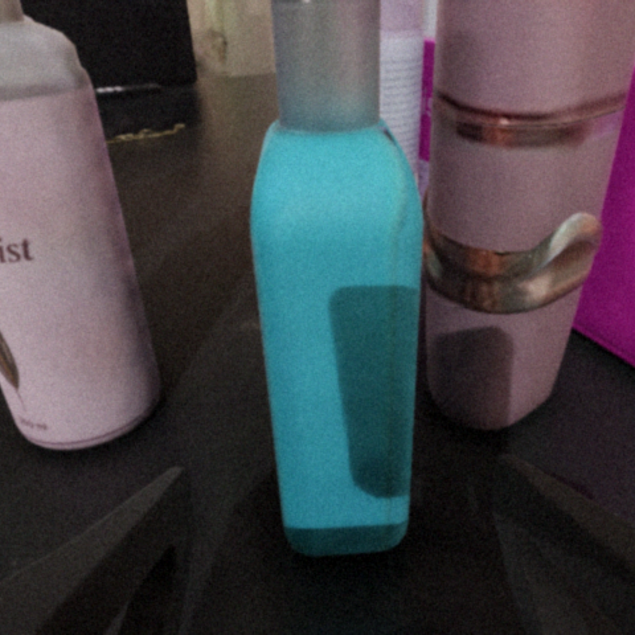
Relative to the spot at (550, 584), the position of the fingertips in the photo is higher.
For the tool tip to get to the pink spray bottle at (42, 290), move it 0.09 m left, 0.02 m up and 0.07 m forward.
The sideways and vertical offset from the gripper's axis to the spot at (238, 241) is 0.06 m left and 0.03 m down.
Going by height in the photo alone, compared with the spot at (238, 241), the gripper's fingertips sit lower.
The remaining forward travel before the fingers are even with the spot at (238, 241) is 0.26 m.
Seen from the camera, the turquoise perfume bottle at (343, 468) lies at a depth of 0.14 m.
